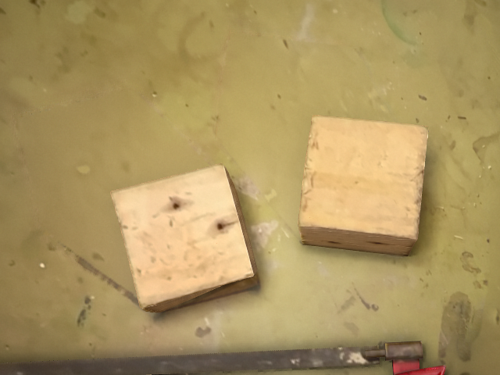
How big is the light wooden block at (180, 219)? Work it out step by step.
True size ≈ 8.3 cm
Endpoints: (169, 176), (200, 295)
Apparent size = sqrt((200 - 169)^2 + (295 - 176)^2) = 123 px
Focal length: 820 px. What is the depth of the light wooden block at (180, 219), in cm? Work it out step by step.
Depth = focal length * true size / apparent size = 820 * 8.3 / 123 = 55.3 cm
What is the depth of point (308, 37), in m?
0.661
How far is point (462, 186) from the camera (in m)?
0.623
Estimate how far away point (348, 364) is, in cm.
58.4
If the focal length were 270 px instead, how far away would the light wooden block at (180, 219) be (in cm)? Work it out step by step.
Depth = focal length * true size / apparent size = 270 * 8.3 / 123 = 18.2 cm
